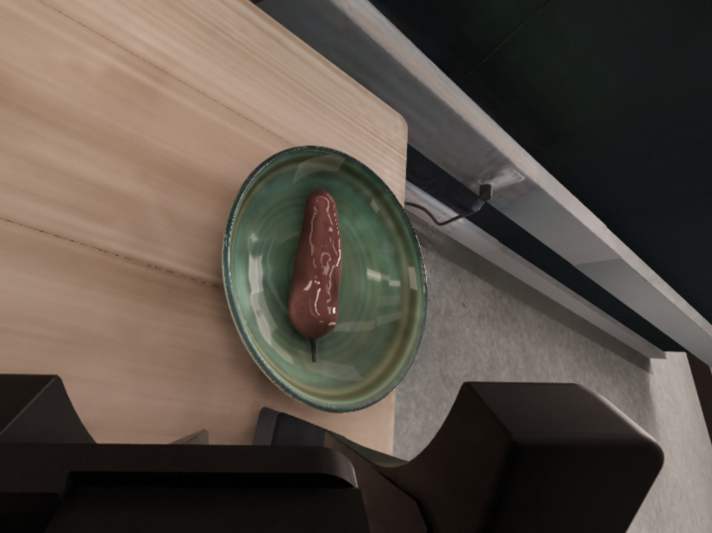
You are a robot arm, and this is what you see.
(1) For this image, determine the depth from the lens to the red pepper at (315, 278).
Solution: 9.9 in
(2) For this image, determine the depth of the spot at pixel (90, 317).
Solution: 6.8 in
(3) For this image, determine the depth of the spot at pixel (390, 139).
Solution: 16.8 in
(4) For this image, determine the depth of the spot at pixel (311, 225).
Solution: 10.5 in
